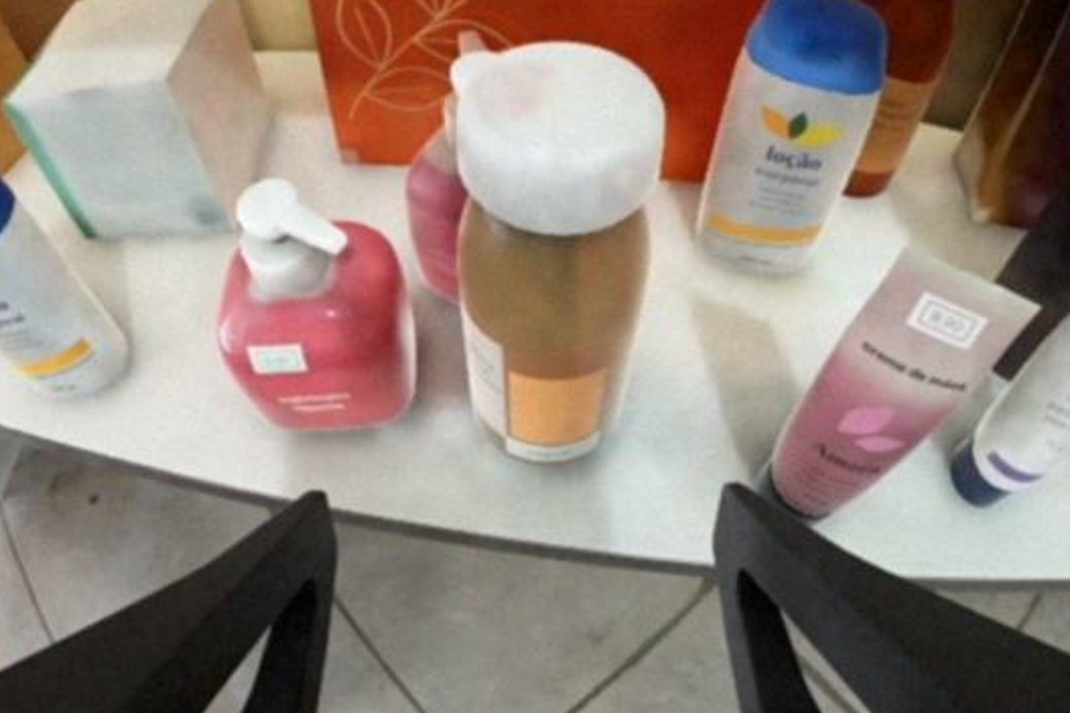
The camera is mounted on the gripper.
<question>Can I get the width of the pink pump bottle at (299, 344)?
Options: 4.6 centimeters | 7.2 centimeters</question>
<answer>7.2 centimeters</answer>
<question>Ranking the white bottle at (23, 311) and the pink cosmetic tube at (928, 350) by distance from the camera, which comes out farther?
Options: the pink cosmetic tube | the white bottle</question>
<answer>the white bottle</answer>
